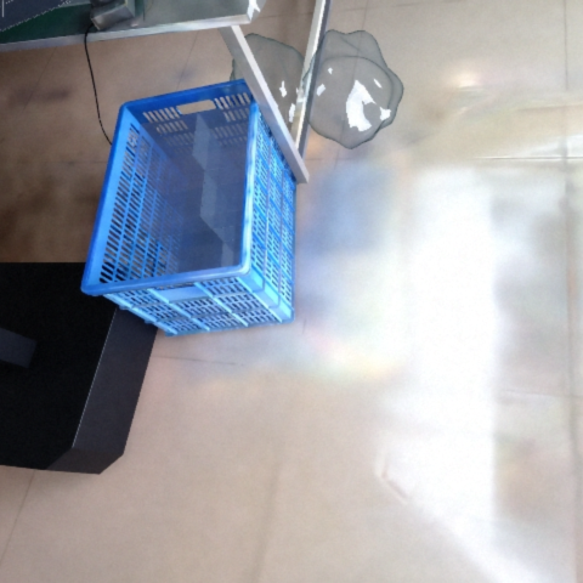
the blue plastic crate @ [275, 299] width, estimated - 2.0 ft
